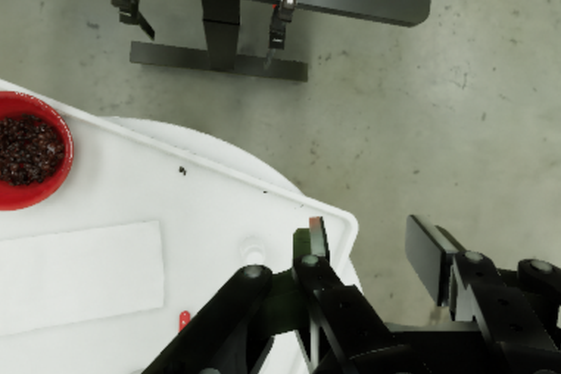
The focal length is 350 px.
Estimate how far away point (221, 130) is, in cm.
129.3
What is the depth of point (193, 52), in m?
1.203
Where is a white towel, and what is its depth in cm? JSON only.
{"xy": [117, 273], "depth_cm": 54.8}
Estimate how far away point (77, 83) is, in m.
1.192
